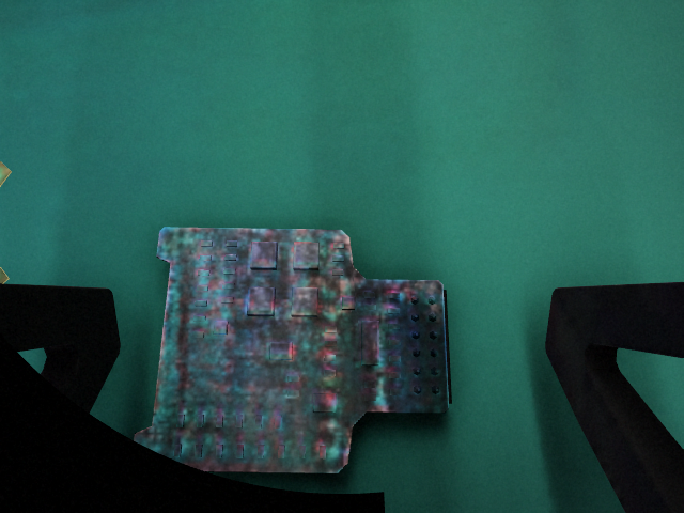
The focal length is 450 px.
Looking from the camera, how much further away is the spot at pixel [512, 124] than the circuit board @ [270, 297] (m)? 0.023
0.06 metres: is the spot at pixel [465, 141] farther than that from the camera? Yes.
distance from camera to the spot at pixel [405, 350] (m)? 0.103
Identify whichever of the spot at pixel [377, 401] and the spot at pixel [327, 187] lies farther from the camera. spot at pixel [327, 187]
depth from camera for the spot at pixel [152, 219]
(in m) 0.117
Compute the depth of the spot at pixel [578, 71] in camera coordinates. (in m) 0.131
Give the 3D distance separating the spot at pixel [405, 350] and the circuit board @ [270, 297]. (in m) 0.033
Estimate the distance that separates the spot at pixel [327, 187] and the spot at pixel [512, 124]. (in m) 0.055
